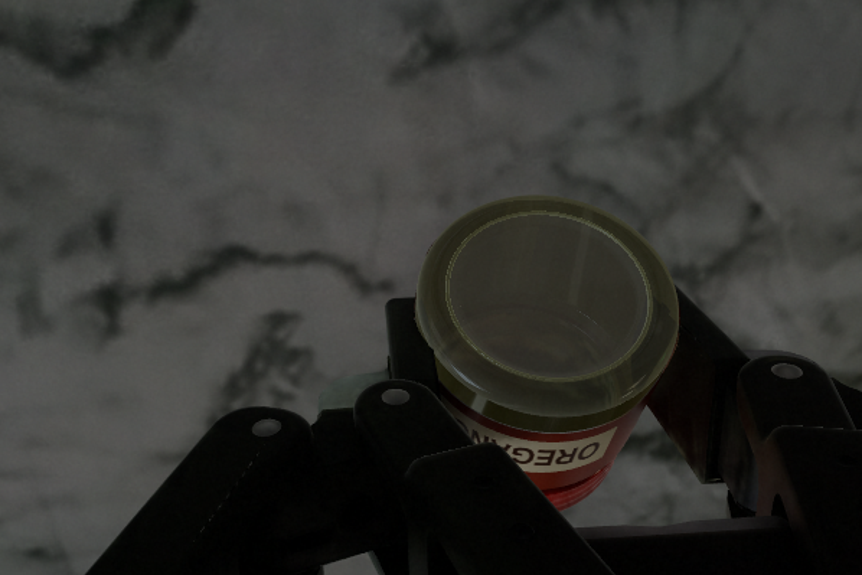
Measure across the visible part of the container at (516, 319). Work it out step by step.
Physical size ≈ 4.4 cm
Opposite edges: (431, 245), (647, 402)
Size in the image = √((647 − 431)² + (402 − 245)²) = 267 px
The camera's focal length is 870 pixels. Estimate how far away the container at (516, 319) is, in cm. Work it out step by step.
Depth = focal length × physical size / size in the image = 870 × 4.4 / 267 = 14.3 cm
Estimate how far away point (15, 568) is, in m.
0.258
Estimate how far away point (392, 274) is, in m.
0.229
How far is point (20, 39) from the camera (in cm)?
20.4
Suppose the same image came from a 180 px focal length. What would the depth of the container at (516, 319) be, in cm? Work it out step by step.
Depth = focal length × physical size / size in the image = 180 × 4.4 / 267 = 3.0 cm
